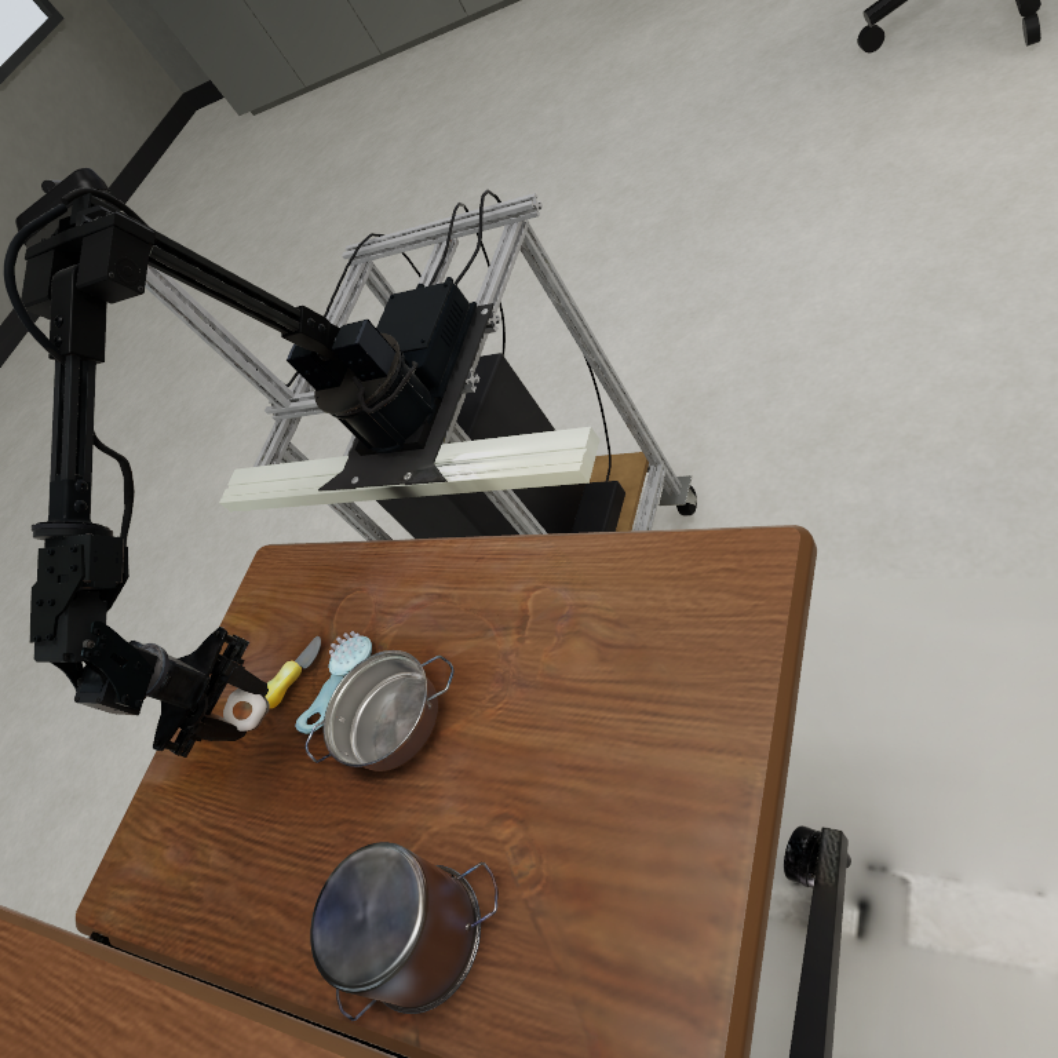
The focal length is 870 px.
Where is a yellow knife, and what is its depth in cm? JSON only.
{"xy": [277, 686], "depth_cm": 79.9}
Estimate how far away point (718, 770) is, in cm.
57.1
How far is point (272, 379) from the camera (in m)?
1.030
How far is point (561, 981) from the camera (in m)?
0.543
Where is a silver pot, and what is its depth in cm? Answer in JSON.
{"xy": [391, 692], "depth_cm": 74.7}
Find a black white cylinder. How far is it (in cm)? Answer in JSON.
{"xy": [245, 714], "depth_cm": 70.2}
